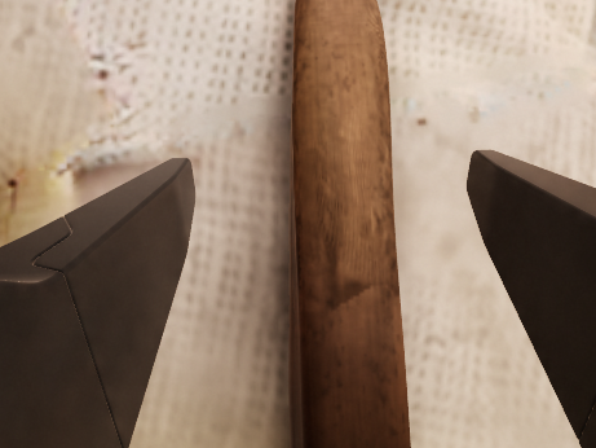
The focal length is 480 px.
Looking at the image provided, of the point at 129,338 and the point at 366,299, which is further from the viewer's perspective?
the point at 366,299

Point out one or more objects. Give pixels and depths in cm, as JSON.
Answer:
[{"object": "flat brown wooden stick", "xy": [340, 247], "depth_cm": 15.1}]

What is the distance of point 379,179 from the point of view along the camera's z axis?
15.5 centimetres

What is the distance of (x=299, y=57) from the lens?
15.9cm

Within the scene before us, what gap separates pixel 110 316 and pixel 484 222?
74 mm

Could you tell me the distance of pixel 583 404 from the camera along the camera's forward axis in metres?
0.08

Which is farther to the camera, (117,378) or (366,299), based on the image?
(366,299)

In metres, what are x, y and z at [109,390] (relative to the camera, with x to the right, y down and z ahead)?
(-0.027, 0.024, 0.073)

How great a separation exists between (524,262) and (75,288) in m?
0.07

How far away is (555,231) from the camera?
0.254 ft

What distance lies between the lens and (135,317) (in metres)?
0.08

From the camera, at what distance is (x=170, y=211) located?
9.1 centimetres

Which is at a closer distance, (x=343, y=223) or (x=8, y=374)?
(x=8, y=374)

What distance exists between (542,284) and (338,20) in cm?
11.6

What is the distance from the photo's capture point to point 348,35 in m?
0.16

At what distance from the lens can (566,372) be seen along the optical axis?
0.08 metres

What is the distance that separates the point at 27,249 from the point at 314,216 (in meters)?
0.10

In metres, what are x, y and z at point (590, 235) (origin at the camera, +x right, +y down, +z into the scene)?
(0.043, 0.001, 0.070)
